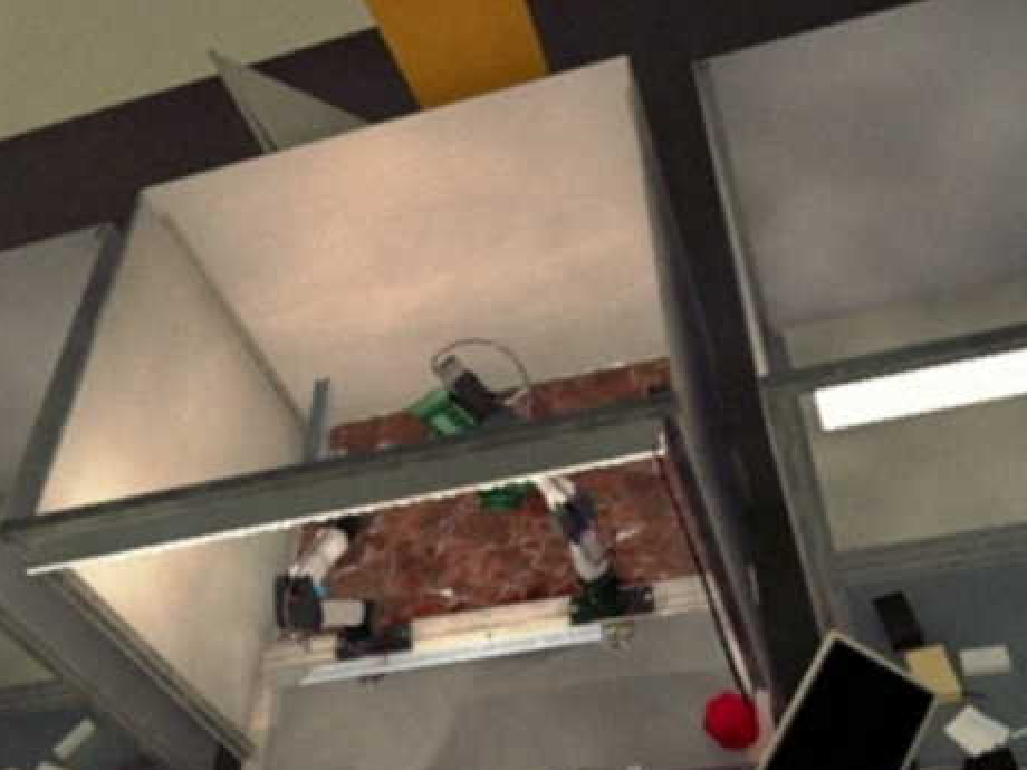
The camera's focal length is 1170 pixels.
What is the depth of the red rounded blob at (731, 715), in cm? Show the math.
Actual size: about 11.6 cm
Edges: (731, 692), (731, 749)
Apparent size = 749 - 692 = 57 px
Depth = focal length * actual size / apparent size = 1170 * 11.6 / 57 = 238.1 cm
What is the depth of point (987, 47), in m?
2.576
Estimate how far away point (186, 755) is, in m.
2.811
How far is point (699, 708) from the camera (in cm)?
251.8
